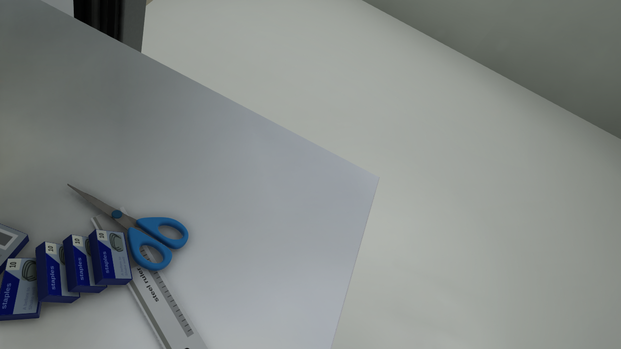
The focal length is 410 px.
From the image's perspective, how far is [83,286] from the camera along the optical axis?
1.165 feet

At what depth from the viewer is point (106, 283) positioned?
0.370 m

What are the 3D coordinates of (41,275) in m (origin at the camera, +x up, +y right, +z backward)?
(-0.085, -0.227, -0.348)

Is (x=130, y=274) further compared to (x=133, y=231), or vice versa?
(x=133, y=231)

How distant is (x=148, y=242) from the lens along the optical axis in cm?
41.4

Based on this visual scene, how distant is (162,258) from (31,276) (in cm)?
10.9

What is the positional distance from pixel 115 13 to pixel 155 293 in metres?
0.633

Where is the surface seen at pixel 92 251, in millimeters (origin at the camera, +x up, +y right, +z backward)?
(-70, -199, -378)

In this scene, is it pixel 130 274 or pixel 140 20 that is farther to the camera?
pixel 140 20

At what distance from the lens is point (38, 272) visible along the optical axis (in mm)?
351

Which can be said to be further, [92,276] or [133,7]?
[133,7]

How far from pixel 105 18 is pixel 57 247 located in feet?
2.050

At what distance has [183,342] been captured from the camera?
37.7 cm

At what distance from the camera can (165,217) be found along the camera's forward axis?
0.440 metres

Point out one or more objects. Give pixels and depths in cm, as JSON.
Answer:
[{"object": "staple box", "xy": [82, 272], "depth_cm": 36.2}, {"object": "blue handled scissors", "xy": [133, 241], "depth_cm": 40.7}]

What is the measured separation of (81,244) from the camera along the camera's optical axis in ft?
1.237

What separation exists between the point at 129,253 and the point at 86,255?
42mm

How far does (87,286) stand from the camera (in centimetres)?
35.8
